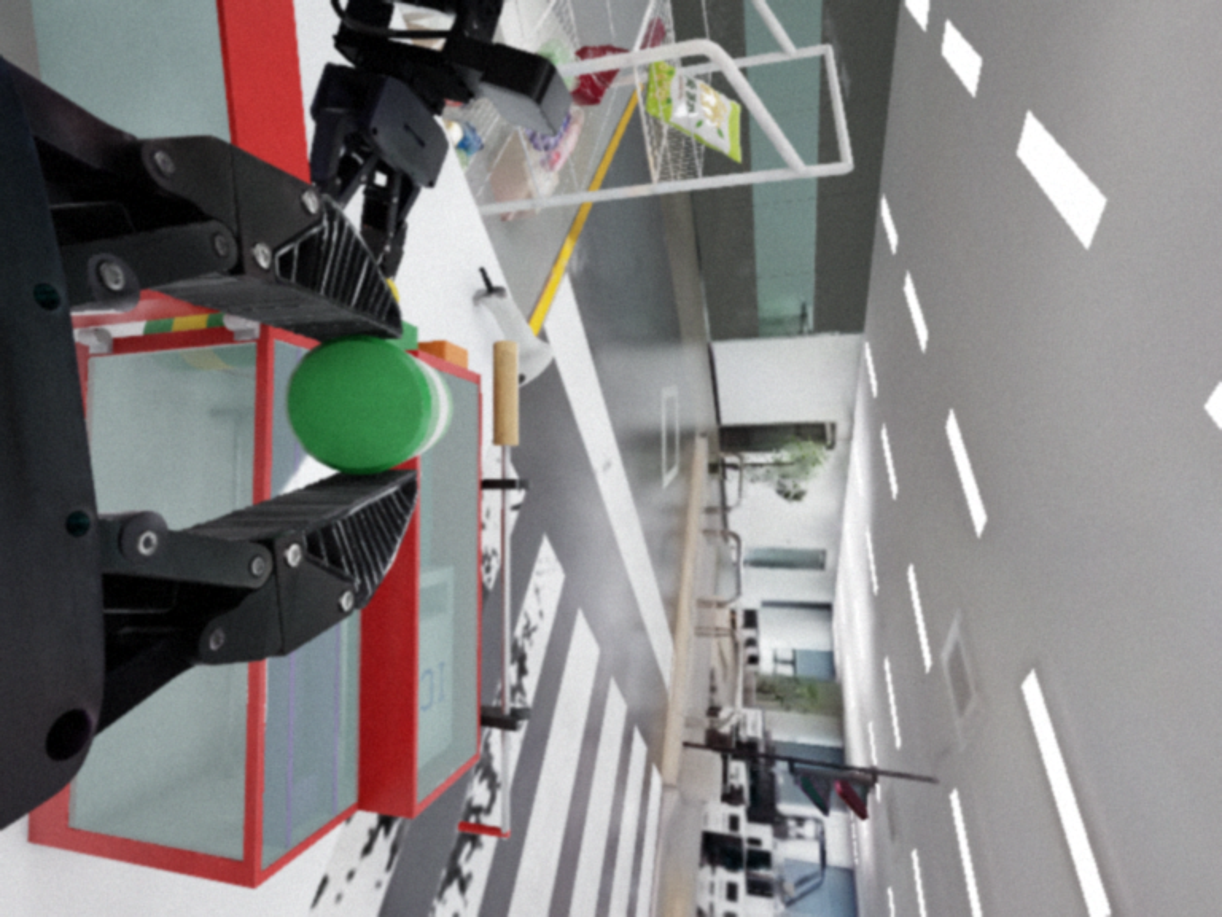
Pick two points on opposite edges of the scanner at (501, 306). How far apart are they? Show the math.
Physical size ≈ 17.5 cm
Edges: (480, 267), (539, 374)
Size in pixels = √((539 − 480)² + (374 − 267)²) = 122 px
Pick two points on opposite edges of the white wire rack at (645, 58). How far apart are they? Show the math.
Physical size ≈ 36.2 cm
Edges: (644, 13), (664, 192)
Size in pixels = √((664 − 644)² + (192 − 13)²) = 180 px
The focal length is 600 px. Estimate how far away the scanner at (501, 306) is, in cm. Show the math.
Distance = focal length × physical size / size in pixels = 600 × 17.5 / 122 = 86.1 cm
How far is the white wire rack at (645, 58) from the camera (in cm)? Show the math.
Distance = focal length × physical size / size in pixels = 600 × 36.2 / 180 = 120.7 cm
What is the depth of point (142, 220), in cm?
10.5
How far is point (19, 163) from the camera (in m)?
0.062
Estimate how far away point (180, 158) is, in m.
0.099
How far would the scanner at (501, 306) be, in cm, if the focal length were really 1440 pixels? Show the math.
Distance = focal length × physical size / size in pixels = 1440 × 17.5 / 122 = 206.6 cm
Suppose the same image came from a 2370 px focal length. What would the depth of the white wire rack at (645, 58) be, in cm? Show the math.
Distance = focal length × physical size / size in pixels = 2370 × 36.2 / 180 = 476.6 cm
